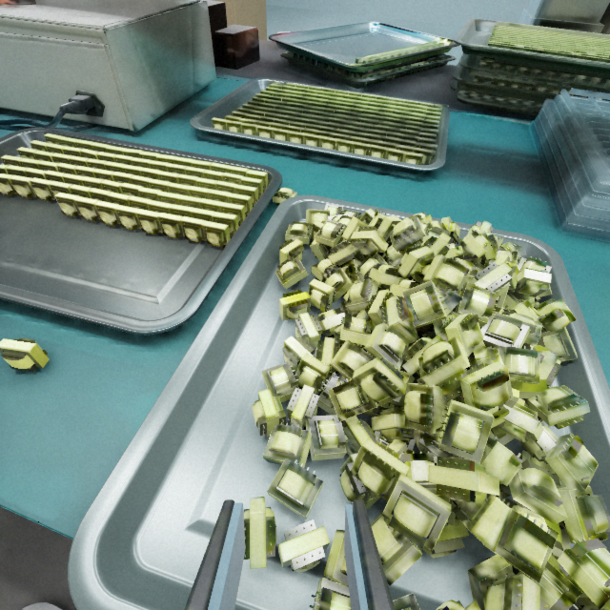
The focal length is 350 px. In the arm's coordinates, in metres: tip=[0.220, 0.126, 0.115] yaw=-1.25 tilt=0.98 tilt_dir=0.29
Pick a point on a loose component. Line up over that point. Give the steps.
Loose component: at (297, 550)
Going straight down, the gripper lands at: (291, 553)
Gap right in the picture ≈ 0.003 m
Gap up in the picture ≈ 0.001 m
Picture right, in the arm's axes = (cos(yaw), sin(yaw)) = (cos(-1.25), sin(-1.25)) = (0.315, -0.949)
Picture up, in the arm's axes = (-sin(yaw), cos(yaw)) = (0.949, 0.315)
Move = gap right · picture right + gap up · picture up = 0.003 · (0.315, -0.949) + 0.001 · (0.949, 0.315) = (0.002, -0.003) m
Target = tip + move = (0.220, 0.126) + (0.002, -0.003) = (0.222, 0.123) m
Length of the move = √(0.002² + (-0.003)²) = 0.004 m
Lined up to begin with (within 0.02 m)? 0.004 < 0.02, so yes
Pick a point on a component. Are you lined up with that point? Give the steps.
Component: at (126, 215)
Going straight down, the gripper lands at: (291, 553)
Gap right in the picture ≈ -0.179 m
Gap up in the picture ≈ 0.289 m
Picture right, in the arm's axes = (cos(yaw), sin(yaw)) = (cos(-1.25), sin(-1.25)) = (0.315, -0.949)
Picture up, in the arm's axes = (-sin(yaw), cos(yaw)) = (0.949, 0.315)
Move = gap right · picture right + gap up · picture up = -0.179 · (0.315, -0.949) + 0.289 · (0.949, 0.315) = (0.218, 0.261) m
Target = tip + move = (0.220, 0.126) + (0.218, 0.261) = (0.438, 0.387) m
Length of the move = √(0.218² + 0.261²) = 0.340 m
Lined up (within 0.02 m)? 0.340 ≥ 0.02, so no
